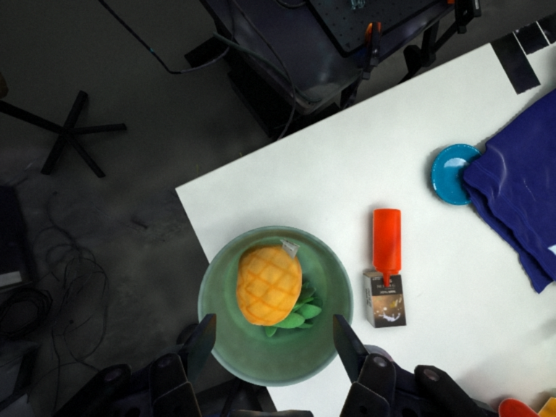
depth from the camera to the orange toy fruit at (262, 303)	172 mm.
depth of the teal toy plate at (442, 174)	270 mm.
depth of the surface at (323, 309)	211 mm.
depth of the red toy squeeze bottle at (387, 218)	237 mm.
